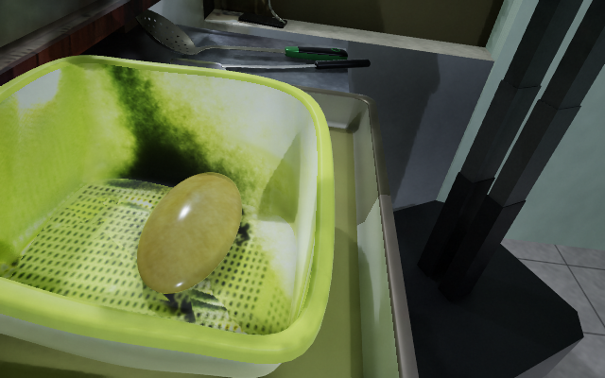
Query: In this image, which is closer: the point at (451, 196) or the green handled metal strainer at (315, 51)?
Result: the green handled metal strainer at (315, 51)
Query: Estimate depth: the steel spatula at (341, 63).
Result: 723 millimetres
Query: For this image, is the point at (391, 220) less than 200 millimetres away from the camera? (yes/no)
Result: no
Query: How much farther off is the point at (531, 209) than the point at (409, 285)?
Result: 492 millimetres
